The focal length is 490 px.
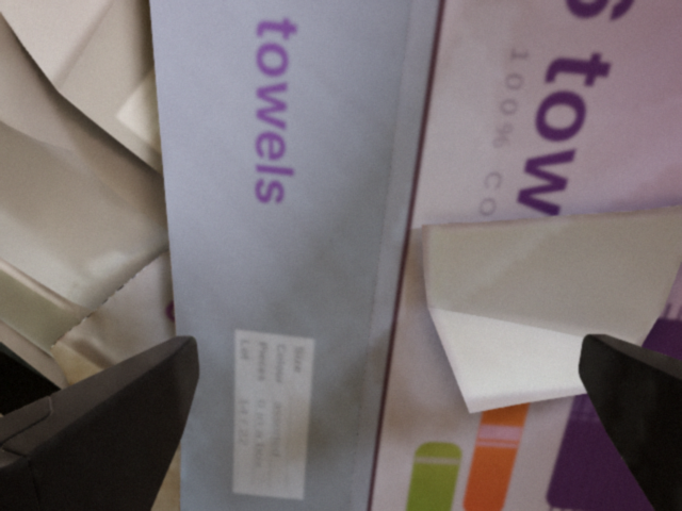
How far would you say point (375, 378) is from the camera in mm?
197

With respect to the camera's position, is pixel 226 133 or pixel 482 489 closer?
pixel 226 133

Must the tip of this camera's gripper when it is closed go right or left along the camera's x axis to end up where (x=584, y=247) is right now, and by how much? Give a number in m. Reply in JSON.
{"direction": "right", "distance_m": 0.076}

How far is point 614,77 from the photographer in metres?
0.154

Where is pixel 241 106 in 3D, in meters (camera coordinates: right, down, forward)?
(-0.032, -0.048, 0.156)

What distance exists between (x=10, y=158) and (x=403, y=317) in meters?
0.186

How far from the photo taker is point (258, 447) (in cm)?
21.3

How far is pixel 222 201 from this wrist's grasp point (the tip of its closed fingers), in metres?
0.090

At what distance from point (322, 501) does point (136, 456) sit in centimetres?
16.1

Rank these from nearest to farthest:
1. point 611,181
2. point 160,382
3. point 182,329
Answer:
point 160,382 → point 611,181 → point 182,329

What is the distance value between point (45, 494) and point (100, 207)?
183 mm

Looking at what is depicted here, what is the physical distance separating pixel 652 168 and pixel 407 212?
85 mm

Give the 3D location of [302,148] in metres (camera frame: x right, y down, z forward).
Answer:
(-0.013, -0.035, 0.161)

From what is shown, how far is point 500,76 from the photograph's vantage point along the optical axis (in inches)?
5.99

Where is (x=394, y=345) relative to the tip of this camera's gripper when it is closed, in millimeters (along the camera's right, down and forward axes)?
(10, 12, 81)

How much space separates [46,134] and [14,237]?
2.01 inches

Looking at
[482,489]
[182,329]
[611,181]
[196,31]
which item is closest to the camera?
[196,31]

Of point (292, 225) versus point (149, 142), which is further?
point (149, 142)

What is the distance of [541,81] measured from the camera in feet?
0.504

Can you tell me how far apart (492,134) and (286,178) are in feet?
0.230

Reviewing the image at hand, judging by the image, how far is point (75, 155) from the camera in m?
0.215

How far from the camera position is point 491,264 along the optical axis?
176 mm

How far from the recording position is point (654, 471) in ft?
0.282

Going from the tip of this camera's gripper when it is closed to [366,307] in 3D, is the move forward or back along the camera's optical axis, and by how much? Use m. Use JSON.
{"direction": "forward", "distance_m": 0.075}

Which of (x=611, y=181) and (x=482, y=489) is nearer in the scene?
(x=611, y=181)

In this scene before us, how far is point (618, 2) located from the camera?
0.479 feet

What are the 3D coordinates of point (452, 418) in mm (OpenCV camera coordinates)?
(47, 69, 206)
